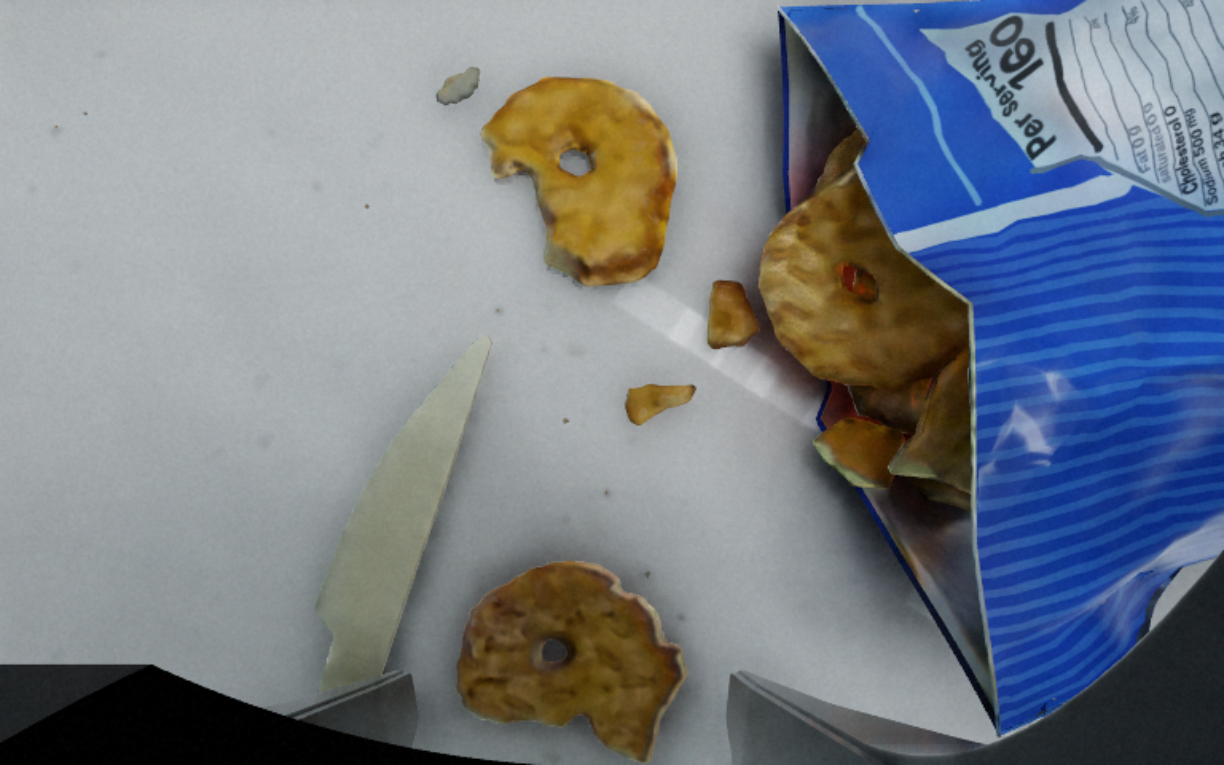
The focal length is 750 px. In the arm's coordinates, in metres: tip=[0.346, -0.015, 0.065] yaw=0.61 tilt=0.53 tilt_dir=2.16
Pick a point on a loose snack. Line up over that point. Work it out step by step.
Loose snack: pixel (614, 649)
Where the gripper would land: (574, 668)
Offset right in the picture ≈ 0.007 m
Offset up in the picture ≈ 0.003 m
Picture right, in the arm's axes = (cos(yaw), sin(yaw)) = (cos(0.61), sin(0.61)) = (0.820, 0.573)
Picture up, in the arm's axes = (-sin(yaw), cos(yaw)) = (-0.573, 0.820)
Move = offset right × picture right + offset up × picture up = 0.007 × (0.820, 0.573) + 0.003 × (-0.573, 0.820) = (0.004, 0.006) m
Goal = tip + move = (0.346, -0.015) + (0.004, 0.006) = (0.350, -0.009) m
Length of the move = √(0.004² + 0.006²) = 0.007 m
Lined up to begin with (within 0.02 m)? 0.007 < 0.02, so yes
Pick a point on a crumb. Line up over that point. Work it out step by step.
Crumb: pixel (451, 93)
Where the gripper would land: (574, 668)
Offset right in the picture ≈ -0.025 m
Offset up in the picture ≈ 0.111 m
Picture right, in the arm's axes = (cos(yaw), sin(yaw)) = (cos(0.61), sin(0.61)) = (0.820, 0.573)
Picture up, in the arm's axes = (-sin(yaw), cos(yaw)) = (-0.573, 0.820)
Move = offset right × picture right + offset up × picture up = -0.025 × (0.820, 0.573) + 0.111 × (-0.573, 0.820) = (-0.084, 0.077) m
Goal = tip + move = (0.346, -0.015) + (-0.084, 0.077) = (0.262, 0.062) m
Length of the move = √((-0.084)² + 0.077²) = 0.114 m
Lined up to begin with (within 0.02 m)? 0.114 ≥ 0.02, so no
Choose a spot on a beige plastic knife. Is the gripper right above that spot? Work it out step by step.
Beige plastic knife: pixel (356, 623)
Where the gripper would land: (574, 668)
Offset right in the picture ≈ -0.041 m
Offset up in the picture ≈ 0.007 m
Picture right, in the arm's axes = (cos(yaw), sin(yaw)) = (cos(0.61), sin(0.61)) = (0.820, 0.573)
Picture up, in the arm's axes = (-sin(yaw), cos(yaw)) = (-0.573, 0.820)
Move = offset right × picture right + offset up × picture up = -0.041 × (0.820, 0.573) + 0.007 × (-0.573, 0.820) = (-0.038, -0.018) m
Goal = tip + move = (0.346, -0.015) + (-0.038, -0.018) = (0.308, -0.033) m
Length of the move = √((-0.038)² + (-0.018)²) = 0.042 m
Lined up (within 0.02 m)? 0.042 ≥ 0.02, so no
